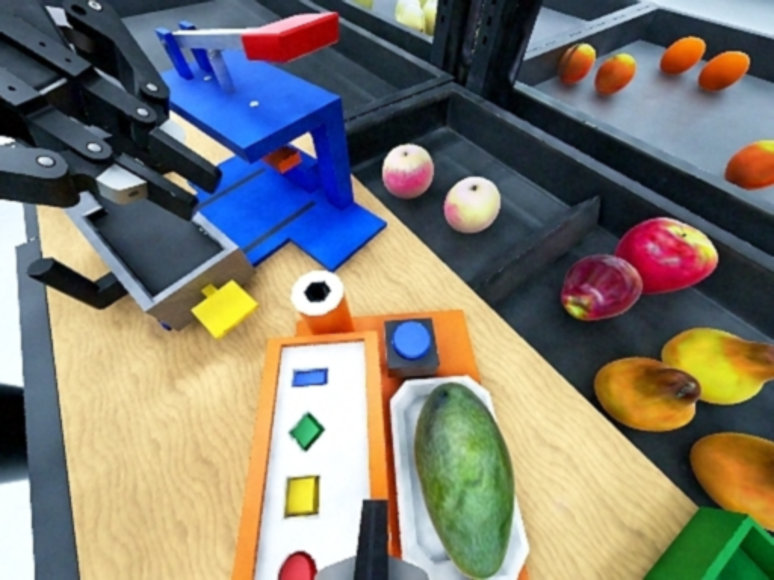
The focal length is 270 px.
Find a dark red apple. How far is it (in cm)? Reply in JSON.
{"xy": [613, 281], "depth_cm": 31.1}
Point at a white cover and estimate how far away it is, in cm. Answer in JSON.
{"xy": [309, 535], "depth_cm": 14.1}
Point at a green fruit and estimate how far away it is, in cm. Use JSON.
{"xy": [455, 505], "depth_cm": 14.7}
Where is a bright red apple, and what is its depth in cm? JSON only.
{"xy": [674, 248], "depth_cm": 31.9}
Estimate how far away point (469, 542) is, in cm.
14.3
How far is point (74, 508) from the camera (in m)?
0.192
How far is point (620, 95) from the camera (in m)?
0.673
